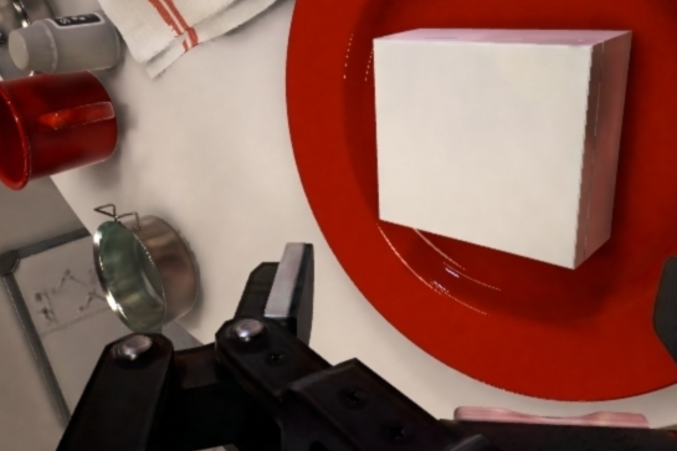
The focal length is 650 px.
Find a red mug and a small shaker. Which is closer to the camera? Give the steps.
Red mug: at (6, 123), depth ≈ 54.1 cm
Small shaker: at (70, 36), depth ≈ 47.0 cm
Compare the depths: 47.0 < 54.1
Answer: small shaker
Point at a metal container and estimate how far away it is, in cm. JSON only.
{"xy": [134, 272], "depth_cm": 57.7}
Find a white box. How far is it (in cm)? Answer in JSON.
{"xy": [614, 42], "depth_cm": 24.4}
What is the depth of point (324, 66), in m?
0.34
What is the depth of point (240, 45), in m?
0.41
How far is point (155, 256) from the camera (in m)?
0.50
